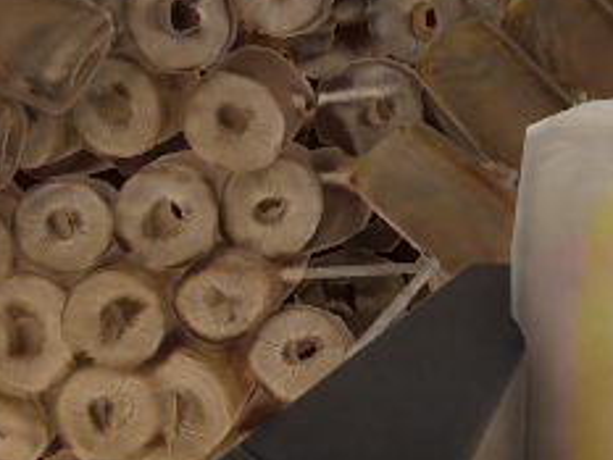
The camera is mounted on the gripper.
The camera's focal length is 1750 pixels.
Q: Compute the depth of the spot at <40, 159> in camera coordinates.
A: The depth is 33.2 cm.
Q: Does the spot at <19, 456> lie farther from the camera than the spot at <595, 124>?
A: yes
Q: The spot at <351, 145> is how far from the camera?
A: I'd say 34.8 cm.
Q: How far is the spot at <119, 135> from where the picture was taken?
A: It's about 33.1 cm away.
